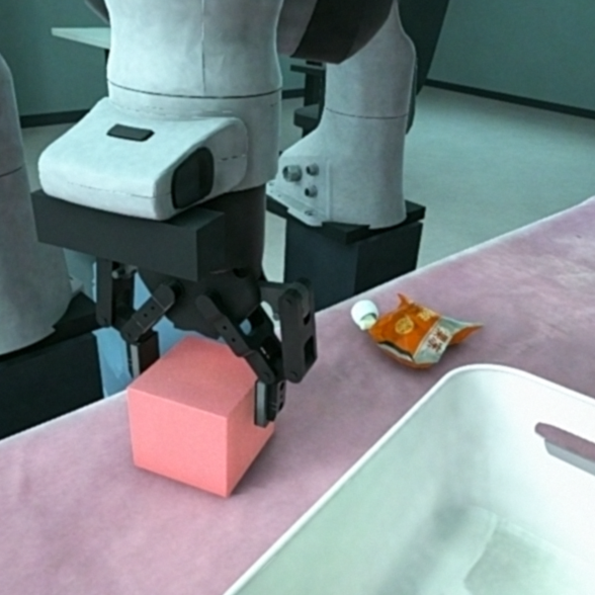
**From the camera, how far is the spot at pixel (x=62, y=387)?
A: 14in B: 22in**
B

**closest to cam between the orange crumpled snack bag at (x=410, y=339) and the spot at pixel (x=308, y=582)?
A: the orange crumpled snack bag at (x=410, y=339) B: the spot at pixel (x=308, y=582)**
B

**Find the depth of the spot at pixel (x=457, y=357).
A: 22in B: 34in C: 52in**
A

**Between the spot at pixel (x=457, y=357) and the orange crumpled snack bag at (x=410, y=339), how far is it?
A: 2in B: 4in**
A

**What's the camera depth reading for the spot at pixel (x=63, y=460)?
A: 25in B: 17in C: 37in**
B

**is the camera less than 7.4in away from the spot at pixel (x=217, y=374)
A: Yes B: No**
B

**i need the depth for the spot at pixel (x=22, y=175)
A: 20in B: 10in**
A

